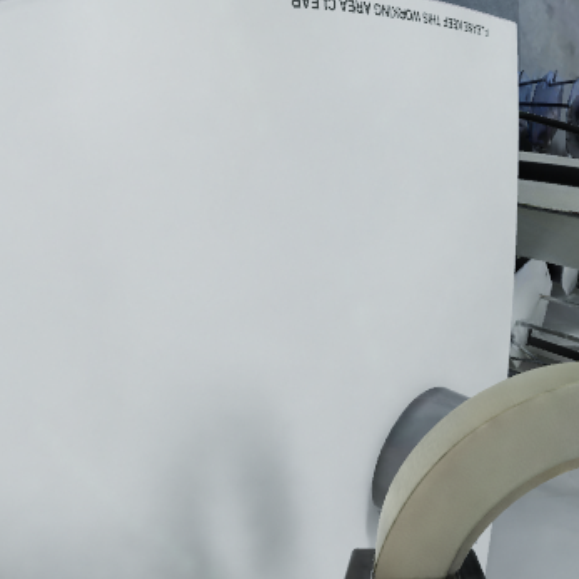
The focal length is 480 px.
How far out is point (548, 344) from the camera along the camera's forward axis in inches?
47.07

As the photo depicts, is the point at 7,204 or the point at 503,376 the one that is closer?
the point at 7,204

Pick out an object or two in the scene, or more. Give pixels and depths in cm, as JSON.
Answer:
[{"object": "beige tape roll", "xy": [448, 518], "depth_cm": 9.2}]

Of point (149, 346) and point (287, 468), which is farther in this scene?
point (287, 468)

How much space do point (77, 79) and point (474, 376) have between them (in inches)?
12.41

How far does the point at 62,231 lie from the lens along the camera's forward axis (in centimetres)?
14.2

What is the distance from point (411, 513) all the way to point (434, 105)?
216mm

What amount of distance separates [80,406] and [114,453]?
2.4 centimetres

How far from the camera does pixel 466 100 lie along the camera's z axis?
0.257 meters

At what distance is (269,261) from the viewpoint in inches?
7.74

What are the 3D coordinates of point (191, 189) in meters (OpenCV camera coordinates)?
(-0.036, -0.036, 0.168)

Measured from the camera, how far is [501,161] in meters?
0.295

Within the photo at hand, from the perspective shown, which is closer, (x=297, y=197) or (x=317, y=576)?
(x=297, y=197)

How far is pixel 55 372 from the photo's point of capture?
0.147 meters

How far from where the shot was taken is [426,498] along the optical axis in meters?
0.093

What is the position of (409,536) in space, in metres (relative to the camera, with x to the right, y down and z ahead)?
(0.026, 0.055, 0.094)

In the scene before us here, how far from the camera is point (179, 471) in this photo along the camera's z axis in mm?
185

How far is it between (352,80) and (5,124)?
0.465ft
